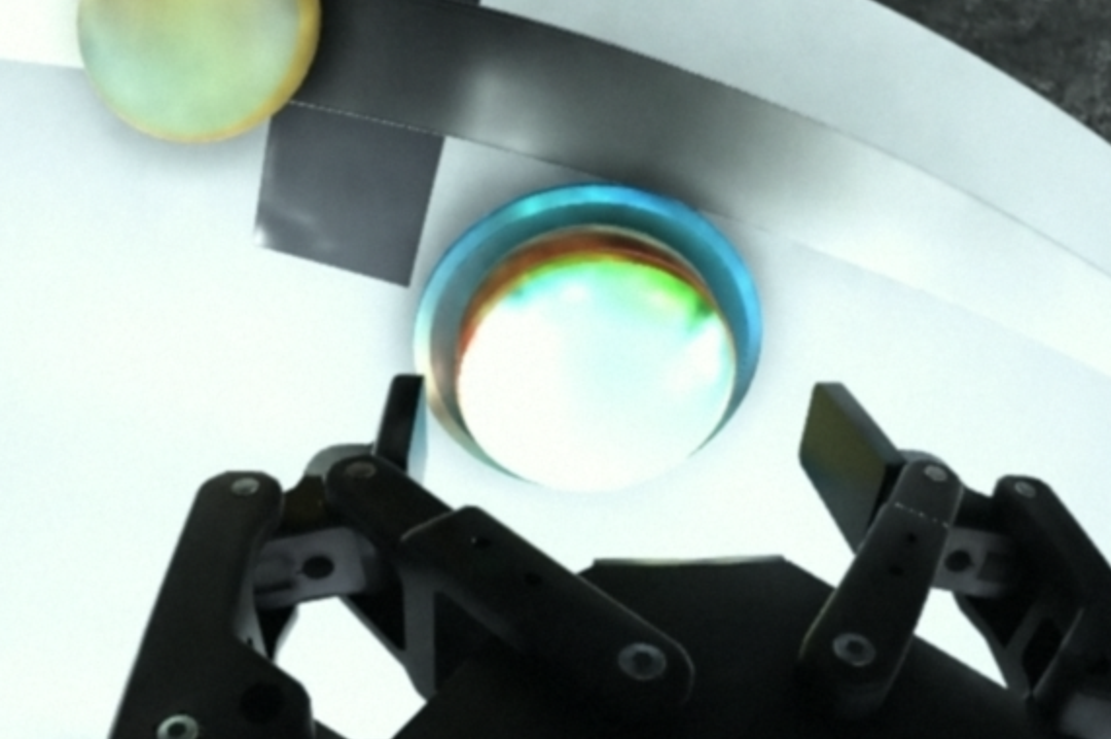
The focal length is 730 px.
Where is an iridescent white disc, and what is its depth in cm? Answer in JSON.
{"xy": [549, 393], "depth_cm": 18.0}
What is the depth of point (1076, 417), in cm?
21.4
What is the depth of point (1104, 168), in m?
0.165
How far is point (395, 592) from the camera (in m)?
0.120
